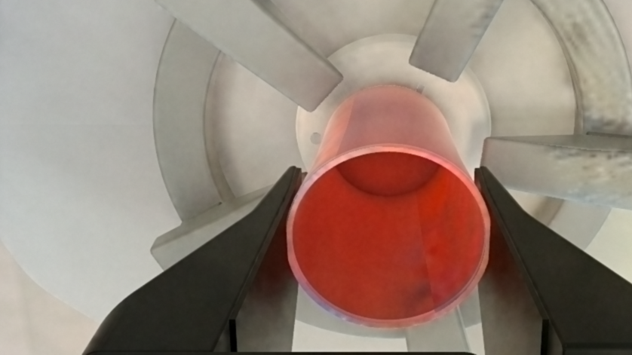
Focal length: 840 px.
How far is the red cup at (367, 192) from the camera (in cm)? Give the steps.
True size ≈ 5.5 cm
Opposite edges: (331, 117), (429, 321)
Size in the image = √((429 - 331)² + (321 - 117)²) = 226 px
Distance from the camera = focal length × true size / size in the image = 840 × 5.5 / 226 = 20.4 cm
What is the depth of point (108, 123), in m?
0.237
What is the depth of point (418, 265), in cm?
19.6
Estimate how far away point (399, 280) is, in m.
0.193
